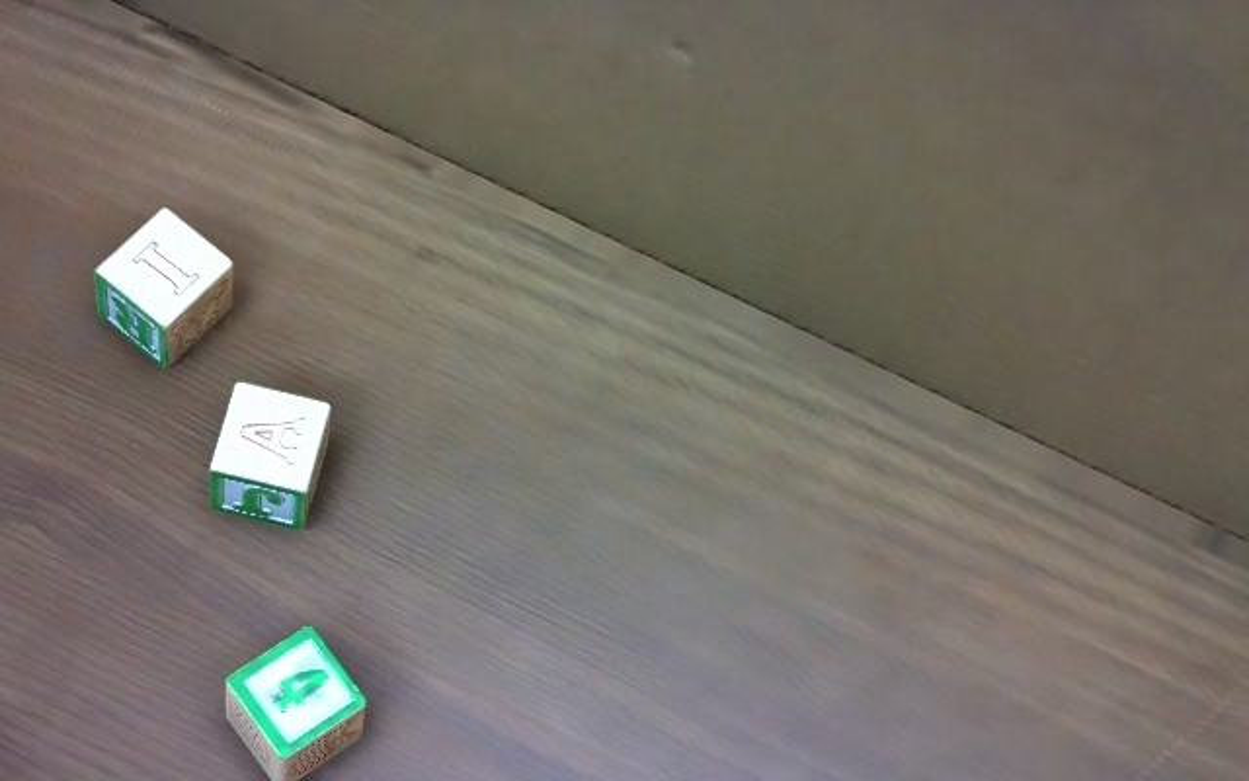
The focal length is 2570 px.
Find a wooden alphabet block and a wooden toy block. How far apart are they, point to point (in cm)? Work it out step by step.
Wooden alphabet block: pixel (246, 479), depth ≈ 75.3 cm
Wooden toy block: pixel (282, 686), depth ≈ 72.6 cm
Difference in the image plane ≈ 5.9 cm
Depth difference = 75.3 − 72.6 = 2.7 cm
Total distance = √(difference in the image plane² + depth difference²) = √(5.9² + 2.7²) = 6.5 cm
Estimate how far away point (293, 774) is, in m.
0.74
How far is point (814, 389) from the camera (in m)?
0.83
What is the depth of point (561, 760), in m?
0.76
